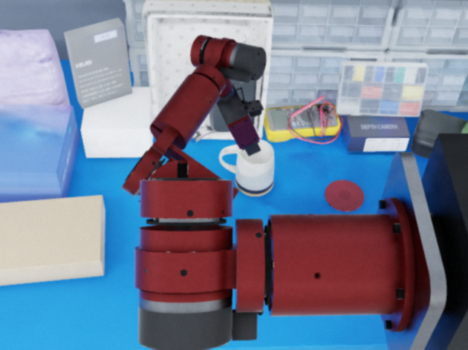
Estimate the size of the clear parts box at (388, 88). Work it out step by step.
Actual size ≈ 20.1 cm
Opposite edges: (338, 87), (424, 90)
Size in the image = √((424 − 338)² + (90 − 87)²) = 86 px
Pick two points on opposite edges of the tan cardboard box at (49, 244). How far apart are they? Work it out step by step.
Actual size ≈ 16.6 cm
Opposite edges: (46, 199), (52, 280)
Size in the image = √((52 − 46)² + (280 − 199)²) = 81 px
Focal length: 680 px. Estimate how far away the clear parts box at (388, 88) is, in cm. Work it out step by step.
Depth = focal length × actual size / size in the image = 680 × 20.1 / 86 = 158.9 cm
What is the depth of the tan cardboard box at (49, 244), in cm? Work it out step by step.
Depth = focal length × actual size / size in the image = 680 × 16.6 / 81 = 139.4 cm
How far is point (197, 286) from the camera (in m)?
0.67
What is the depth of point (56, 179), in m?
1.35
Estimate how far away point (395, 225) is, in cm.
68.5
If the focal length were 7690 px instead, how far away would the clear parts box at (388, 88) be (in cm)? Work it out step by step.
Depth = focal length × actual size / size in the image = 7690 × 20.1 / 86 = 1797.3 cm
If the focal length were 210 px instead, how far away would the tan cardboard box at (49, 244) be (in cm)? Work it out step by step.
Depth = focal length × actual size / size in the image = 210 × 16.6 / 81 = 43.0 cm
